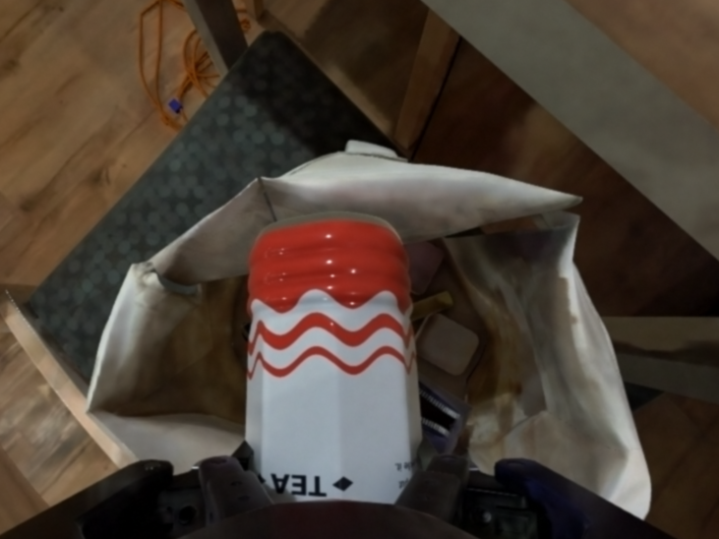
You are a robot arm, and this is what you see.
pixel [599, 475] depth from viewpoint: 0.19 m
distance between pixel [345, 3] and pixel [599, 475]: 1.05 m
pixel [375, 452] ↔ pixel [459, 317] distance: 0.30 m
